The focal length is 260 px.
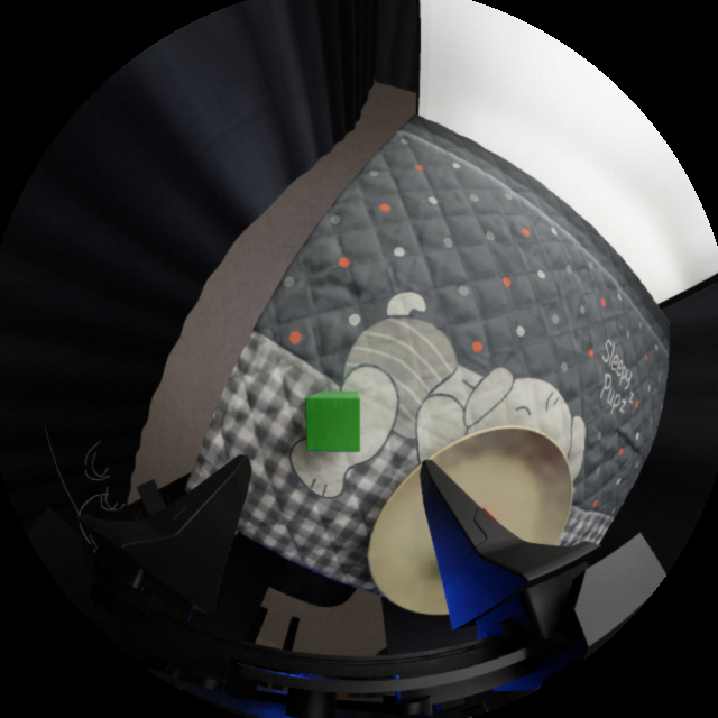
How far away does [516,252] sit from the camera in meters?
0.202

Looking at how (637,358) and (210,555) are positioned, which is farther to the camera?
(637,358)

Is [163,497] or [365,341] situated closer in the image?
[365,341]

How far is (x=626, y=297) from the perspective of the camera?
202 mm

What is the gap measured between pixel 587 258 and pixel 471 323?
197 millimetres

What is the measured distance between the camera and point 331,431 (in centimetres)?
12.6

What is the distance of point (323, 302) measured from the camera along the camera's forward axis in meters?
0.195

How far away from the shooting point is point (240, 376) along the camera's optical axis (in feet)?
0.634

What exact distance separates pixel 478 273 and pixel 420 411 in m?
0.128

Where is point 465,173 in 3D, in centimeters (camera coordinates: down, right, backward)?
(-19.6, 11.2, -20.8)

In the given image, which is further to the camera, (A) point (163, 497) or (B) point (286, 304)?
(A) point (163, 497)

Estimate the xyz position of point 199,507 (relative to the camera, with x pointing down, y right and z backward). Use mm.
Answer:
(51, -55, -67)

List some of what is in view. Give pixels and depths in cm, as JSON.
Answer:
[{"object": "green block", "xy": [336, 415], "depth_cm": 12.7}]

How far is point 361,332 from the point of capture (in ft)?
0.643

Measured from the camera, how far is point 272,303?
0.196 meters

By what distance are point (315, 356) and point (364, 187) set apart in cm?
16.1

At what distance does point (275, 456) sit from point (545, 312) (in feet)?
0.895

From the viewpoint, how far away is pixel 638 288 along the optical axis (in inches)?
8.06
